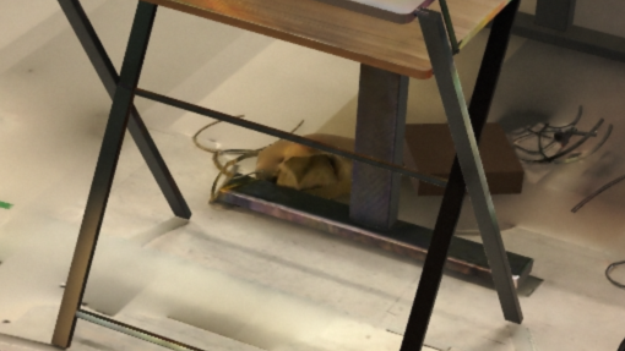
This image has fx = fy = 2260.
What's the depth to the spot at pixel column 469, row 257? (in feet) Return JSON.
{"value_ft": 13.3}
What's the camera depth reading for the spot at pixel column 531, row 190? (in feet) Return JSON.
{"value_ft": 14.4}
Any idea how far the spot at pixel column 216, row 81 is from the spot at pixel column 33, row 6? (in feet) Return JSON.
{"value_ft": 1.7}
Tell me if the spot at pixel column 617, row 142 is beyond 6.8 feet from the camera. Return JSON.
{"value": true}
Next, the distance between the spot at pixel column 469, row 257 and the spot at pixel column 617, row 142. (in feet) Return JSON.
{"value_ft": 2.1}
